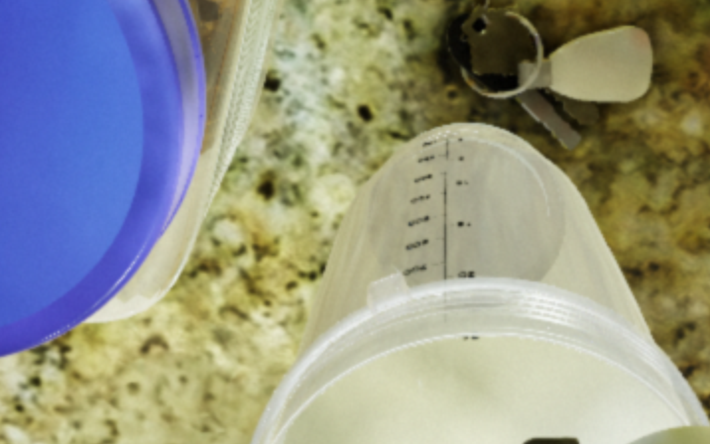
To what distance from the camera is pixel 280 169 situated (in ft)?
1.418

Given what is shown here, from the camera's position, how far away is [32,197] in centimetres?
25.2

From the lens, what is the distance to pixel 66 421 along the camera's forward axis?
47.4cm

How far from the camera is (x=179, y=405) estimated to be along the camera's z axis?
1.539 feet

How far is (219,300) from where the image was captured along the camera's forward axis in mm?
452

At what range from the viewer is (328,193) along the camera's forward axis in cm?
43.4

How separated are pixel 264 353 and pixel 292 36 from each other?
4.65 inches

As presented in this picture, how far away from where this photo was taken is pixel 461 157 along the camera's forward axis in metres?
0.358

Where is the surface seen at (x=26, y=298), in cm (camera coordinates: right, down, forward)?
(-6.6, 1.6, 26.1)

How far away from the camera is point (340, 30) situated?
0.413 m

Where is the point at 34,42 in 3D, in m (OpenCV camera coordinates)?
(-0.059, -0.033, 0.240)

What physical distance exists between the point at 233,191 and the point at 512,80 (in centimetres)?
10.4

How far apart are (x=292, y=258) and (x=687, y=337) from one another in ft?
0.476

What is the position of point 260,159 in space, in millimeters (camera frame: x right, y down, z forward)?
(-32, -21, 431)

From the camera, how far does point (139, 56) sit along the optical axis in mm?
240

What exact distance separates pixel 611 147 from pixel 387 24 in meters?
0.086
